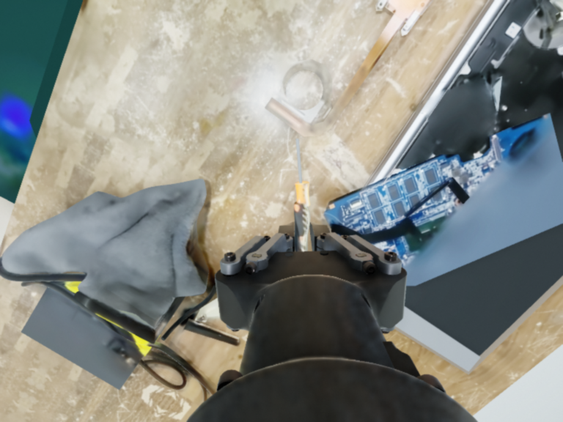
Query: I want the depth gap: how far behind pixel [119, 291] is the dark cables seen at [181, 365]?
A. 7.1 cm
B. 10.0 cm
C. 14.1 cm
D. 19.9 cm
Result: B. 10.0 cm
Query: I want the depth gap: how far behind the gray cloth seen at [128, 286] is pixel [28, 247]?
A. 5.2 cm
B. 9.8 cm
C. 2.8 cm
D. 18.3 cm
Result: A. 5.2 cm
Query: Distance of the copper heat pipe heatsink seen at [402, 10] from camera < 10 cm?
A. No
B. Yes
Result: A. No
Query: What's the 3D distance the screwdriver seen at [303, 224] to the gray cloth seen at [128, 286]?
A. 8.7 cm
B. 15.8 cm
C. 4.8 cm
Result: B. 15.8 cm
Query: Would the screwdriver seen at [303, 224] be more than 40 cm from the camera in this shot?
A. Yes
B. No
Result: B. No
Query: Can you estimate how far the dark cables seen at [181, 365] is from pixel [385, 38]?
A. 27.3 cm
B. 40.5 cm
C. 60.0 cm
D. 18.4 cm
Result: B. 40.5 cm
